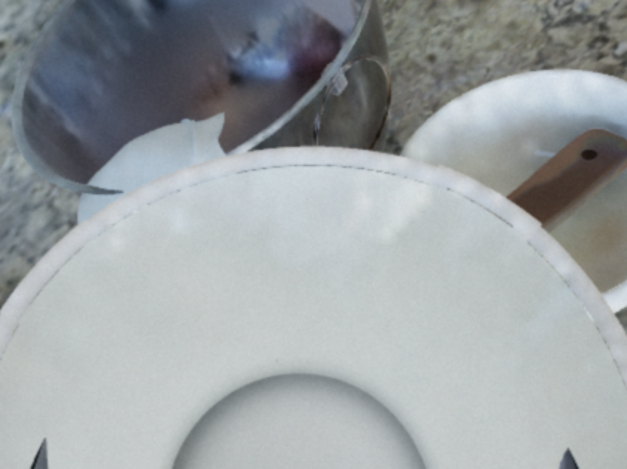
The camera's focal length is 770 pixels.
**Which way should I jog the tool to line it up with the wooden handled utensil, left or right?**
right

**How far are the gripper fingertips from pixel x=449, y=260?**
about 3.6cm

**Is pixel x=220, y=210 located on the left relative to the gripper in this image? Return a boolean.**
true

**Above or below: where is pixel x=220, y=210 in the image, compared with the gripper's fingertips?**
above

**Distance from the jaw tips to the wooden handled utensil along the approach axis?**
about 19.6cm

